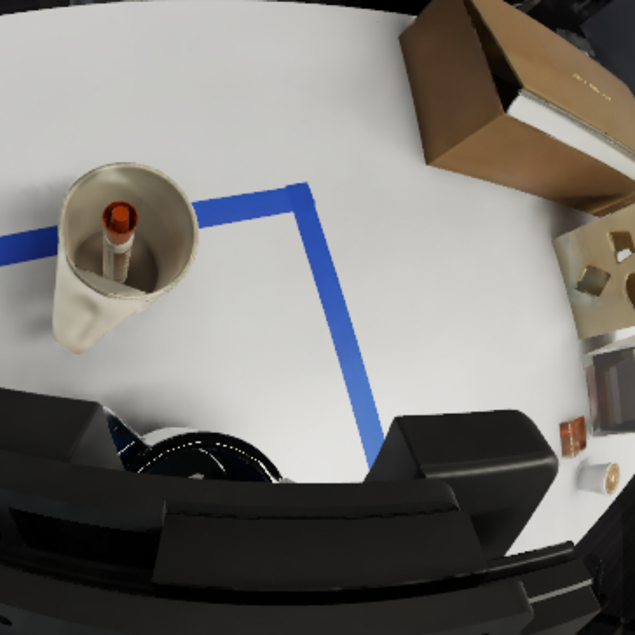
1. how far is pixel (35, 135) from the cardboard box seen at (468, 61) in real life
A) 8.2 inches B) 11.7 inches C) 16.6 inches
C
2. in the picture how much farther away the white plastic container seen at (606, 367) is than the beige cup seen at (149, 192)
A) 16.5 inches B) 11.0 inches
B
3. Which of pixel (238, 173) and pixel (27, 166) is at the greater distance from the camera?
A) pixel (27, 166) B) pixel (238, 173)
B
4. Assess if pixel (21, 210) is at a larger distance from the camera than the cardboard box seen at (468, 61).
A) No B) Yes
A
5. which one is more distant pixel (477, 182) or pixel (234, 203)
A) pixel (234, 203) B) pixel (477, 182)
B
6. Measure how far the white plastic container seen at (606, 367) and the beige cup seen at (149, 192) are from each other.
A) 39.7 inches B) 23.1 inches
B
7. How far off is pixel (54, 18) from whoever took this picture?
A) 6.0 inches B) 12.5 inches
B
